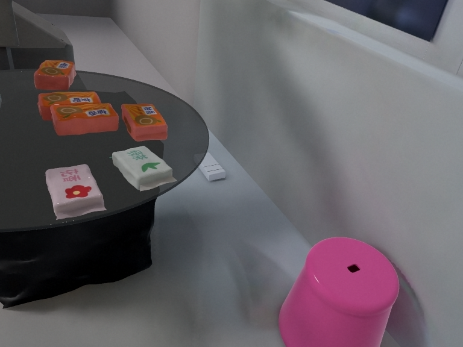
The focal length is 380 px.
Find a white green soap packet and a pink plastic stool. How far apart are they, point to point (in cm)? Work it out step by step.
White green soap packet: at (149, 171), depth ≈ 61.6 cm
Pink plastic stool: at (343, 308), depth ≈ 75.8 cm
Gap across the image ≈ 43.8 cm
Depth gap = 75.8 − 61.6 = 14.2 cm
Straight-line distance = √(gap across the image² + depth gap²) = √(43.8² + 14.2²) = 46.0 cm
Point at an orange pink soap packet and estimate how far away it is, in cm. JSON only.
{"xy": [63, 96], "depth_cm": 75.8}
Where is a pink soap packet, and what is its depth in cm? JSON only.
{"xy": [70, 202], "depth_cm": 52.2}
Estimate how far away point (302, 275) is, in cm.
85.2
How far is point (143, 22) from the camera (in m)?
2.263
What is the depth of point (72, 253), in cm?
82.8
